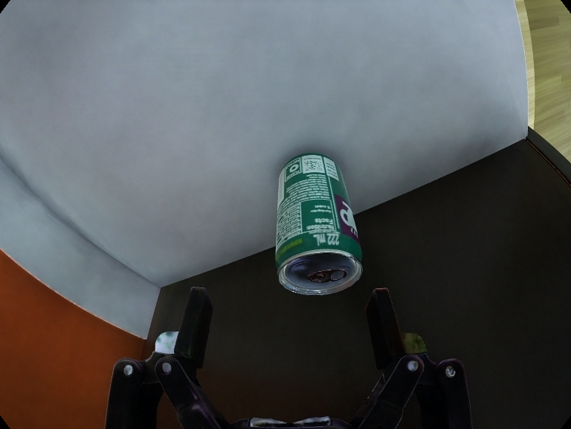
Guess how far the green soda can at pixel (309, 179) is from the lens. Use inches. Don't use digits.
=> Seven inches.
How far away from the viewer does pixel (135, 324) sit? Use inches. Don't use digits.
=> Thirteen inches.
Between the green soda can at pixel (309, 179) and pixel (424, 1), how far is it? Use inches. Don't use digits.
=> Six inches.
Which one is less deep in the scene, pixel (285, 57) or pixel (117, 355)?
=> Pixel (285, 57).
